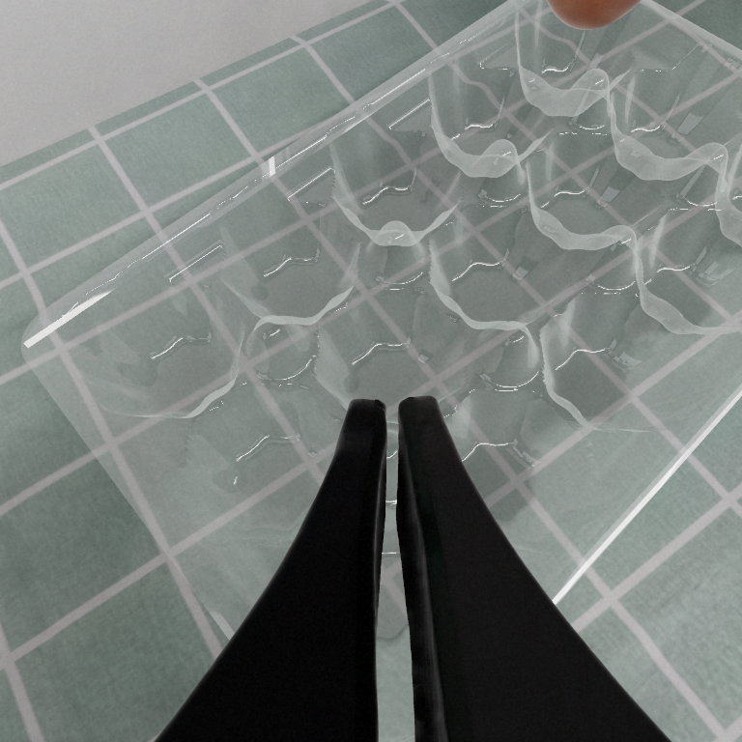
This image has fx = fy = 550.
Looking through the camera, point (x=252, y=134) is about 22.2 centimetres away.
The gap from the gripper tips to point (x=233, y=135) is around 16.8 centimetres.
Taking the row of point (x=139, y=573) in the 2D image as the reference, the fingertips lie above it.
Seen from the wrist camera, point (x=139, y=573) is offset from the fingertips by 6.8 centimetres left.
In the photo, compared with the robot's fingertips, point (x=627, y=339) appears higher.
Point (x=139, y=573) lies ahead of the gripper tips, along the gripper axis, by 0.9 centimetres.
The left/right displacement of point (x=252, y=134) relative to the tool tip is 5.1 centimetres left.
